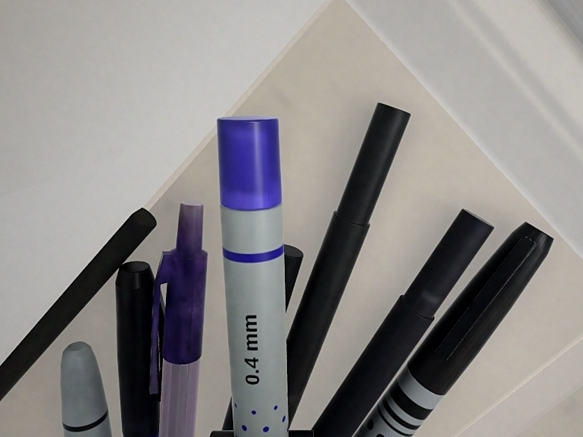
measured depth of the marker at [262, 202]: 6.9 centimetres.
point [195, 306] ↔ the marker at [262, 202] distance: 5.3 centimetres.
lens-to-thin black pen at [75, 305] distance: 11.5 centimetres.
measured distance point [448, 243] to the thin black pen at [75, 305]: 9.6 centimetres.
line length point [132, 231] to point [255, 165]: 5.3 centimetres.
foreground pick, point [448, 243] vs point [244, 381]: Point [244, 381].
est. distance point [278, 414] to point [244, 381]: 1.0 centimetres.
